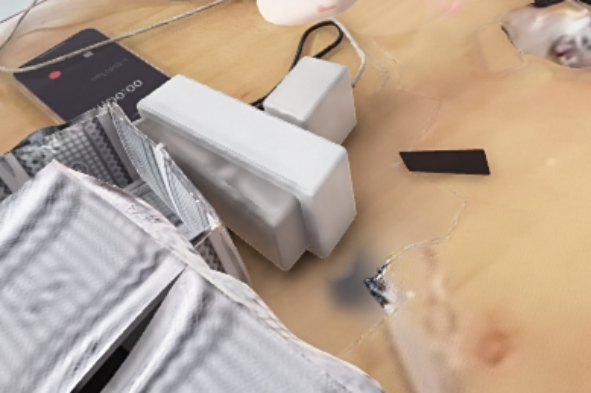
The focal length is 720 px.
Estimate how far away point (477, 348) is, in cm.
32.6
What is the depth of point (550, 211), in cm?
37.4
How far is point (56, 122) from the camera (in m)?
0.505
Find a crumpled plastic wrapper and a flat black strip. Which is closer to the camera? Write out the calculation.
Crumpled plastic wrapper: at (578, 46), depth ≈ 45.5 cm
Flat black strip: at (445, 161), depth ≈ 41.0 cm
Compare the depths: 41.0 < 45.5
Closer: flat black strip
